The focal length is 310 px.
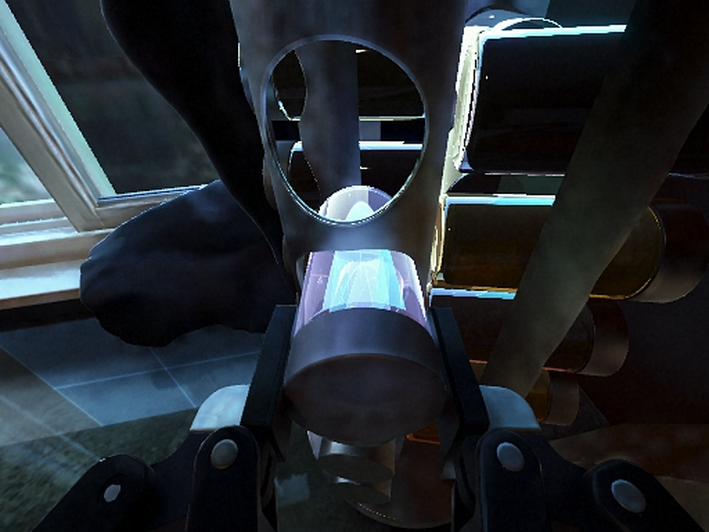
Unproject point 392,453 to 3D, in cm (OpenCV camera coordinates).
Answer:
(2.1, 10.2, 17.1)

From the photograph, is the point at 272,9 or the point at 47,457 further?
the point at 47,457

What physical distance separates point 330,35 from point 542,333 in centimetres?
12.9

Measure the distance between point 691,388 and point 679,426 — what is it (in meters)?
0.029

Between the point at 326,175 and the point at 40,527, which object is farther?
the point at 326,175

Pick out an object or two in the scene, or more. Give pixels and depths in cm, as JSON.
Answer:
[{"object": "clear spice jar", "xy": [331, 293], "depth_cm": 8.7}]

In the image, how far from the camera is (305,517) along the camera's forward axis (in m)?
0.256

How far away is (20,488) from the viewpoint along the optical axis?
27.8 centimetres

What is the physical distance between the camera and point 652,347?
25.3 centimetres

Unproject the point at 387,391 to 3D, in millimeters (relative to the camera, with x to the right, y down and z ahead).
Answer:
(8, 31, 77)

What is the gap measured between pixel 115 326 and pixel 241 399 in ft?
1.159

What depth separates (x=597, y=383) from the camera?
1.018 feet

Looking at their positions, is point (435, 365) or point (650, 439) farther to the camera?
point (650, 439)

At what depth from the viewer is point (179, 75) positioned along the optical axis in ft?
0.672

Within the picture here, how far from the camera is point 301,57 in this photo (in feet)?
0.448

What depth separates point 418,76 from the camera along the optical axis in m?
0.074

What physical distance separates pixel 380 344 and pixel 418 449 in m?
0.245

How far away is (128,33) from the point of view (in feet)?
0.626
